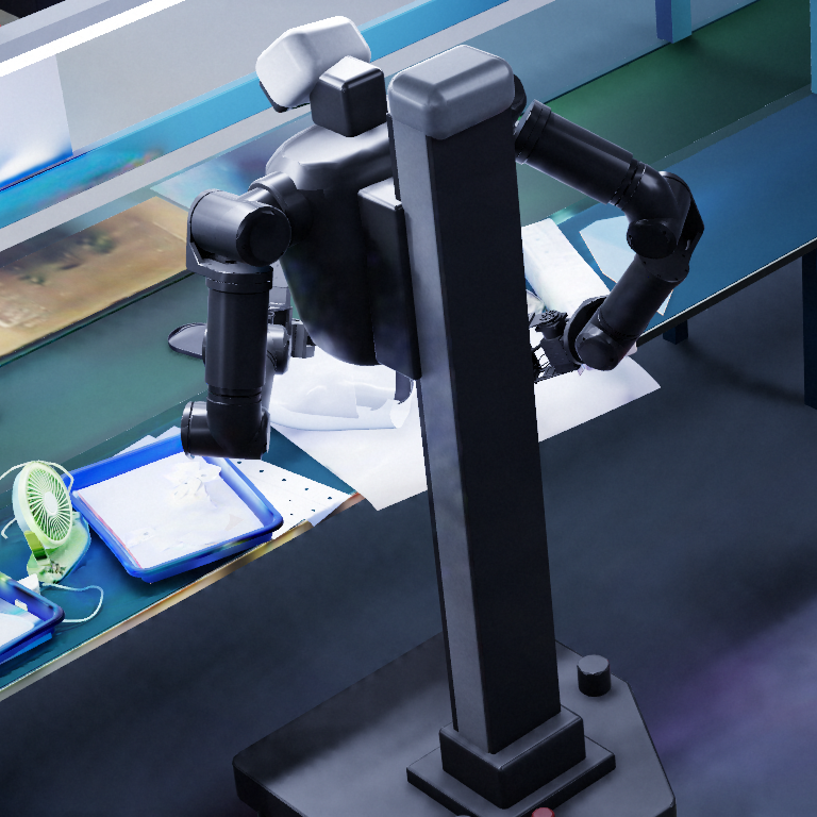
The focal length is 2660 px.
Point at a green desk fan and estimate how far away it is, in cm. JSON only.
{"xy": [45, 522], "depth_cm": 401.3}
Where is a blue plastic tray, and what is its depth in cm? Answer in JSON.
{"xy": [239, 542], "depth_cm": 402.0}
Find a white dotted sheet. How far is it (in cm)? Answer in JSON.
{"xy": [267, 481], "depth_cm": 421.7}
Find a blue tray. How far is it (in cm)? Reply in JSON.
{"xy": [3, 587], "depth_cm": 400.9}
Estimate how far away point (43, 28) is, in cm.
354.9
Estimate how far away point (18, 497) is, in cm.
399.3
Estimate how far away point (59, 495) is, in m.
4.073
